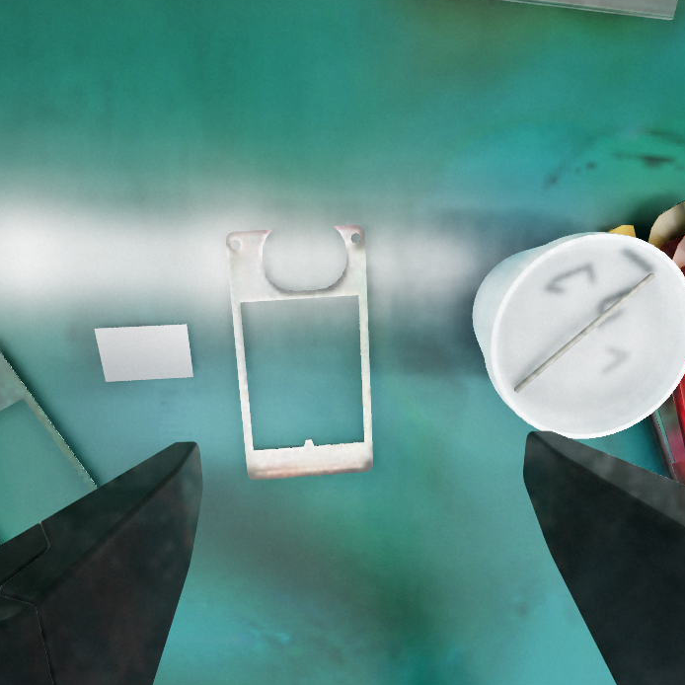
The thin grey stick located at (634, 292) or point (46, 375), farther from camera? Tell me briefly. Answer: I'd go with point (46, 375).
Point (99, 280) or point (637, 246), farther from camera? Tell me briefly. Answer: I'd go with point (99, 280).
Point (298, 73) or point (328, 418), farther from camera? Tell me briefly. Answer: I'd go with point (328, 418).
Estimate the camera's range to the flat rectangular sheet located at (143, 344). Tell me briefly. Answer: Depth: 8.3 in.
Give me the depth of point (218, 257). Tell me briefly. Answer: The depth is 8.2 in.
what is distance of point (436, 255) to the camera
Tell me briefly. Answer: That's 8.4 in.
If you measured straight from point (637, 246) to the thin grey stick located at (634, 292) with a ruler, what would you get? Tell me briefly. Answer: roughly 0.6 in
